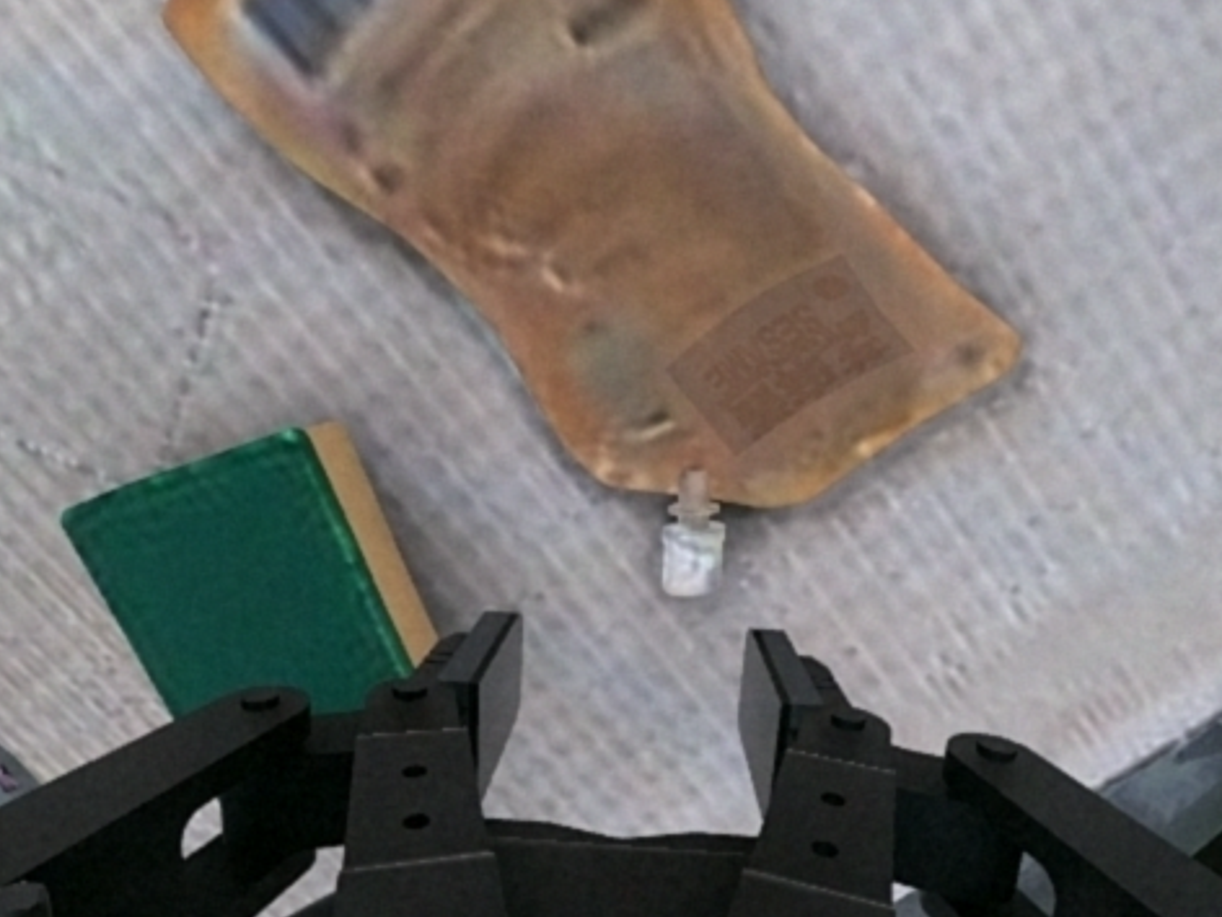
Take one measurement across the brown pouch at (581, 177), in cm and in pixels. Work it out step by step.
Physical size ≈ 9.1 cm
Edges: (463, 293), (741, 23)
Size in pixels = √((741 − 463)² + (293 − 23)²) = 388 px
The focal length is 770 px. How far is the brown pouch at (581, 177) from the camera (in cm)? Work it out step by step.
Distance from the camera = focal length × physical size / size in pixels = 770 × 9.1 / 388 = 18.1 cm
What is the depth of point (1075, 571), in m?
0.229
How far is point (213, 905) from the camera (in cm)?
9.3
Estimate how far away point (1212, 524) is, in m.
0.226
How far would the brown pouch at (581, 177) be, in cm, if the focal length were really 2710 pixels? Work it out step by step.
Distance from the camera = focal length × physical size / size in pixels = 2710 × 9.1 / 388 = 63.6 cm
